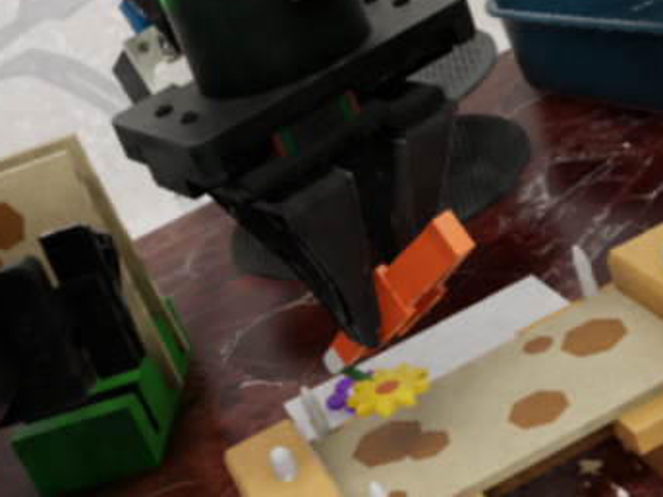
Query: Please estimate how far the tweezers at pixel (439,244) lies from the yellow flower at pixel (410,383). [inches] Answer in JSON.
Result: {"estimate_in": 4.3}
Query: Give me the direct distance from the blue bin at pixel (625,33) to the spot at pixel (144,43). [inches] Answer in JSON.
Result: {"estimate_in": 15.1}
Query: Can you tell how far the tweezers at pixel (439,244) is from the camera, in inches? Answer in JSON.
Result: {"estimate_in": 15.9}
Query: How far does the yellow flower at pixel (410,383) lie from the point of view of this shot, in inches? Answer in JSON.
Result: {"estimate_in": 19.7}
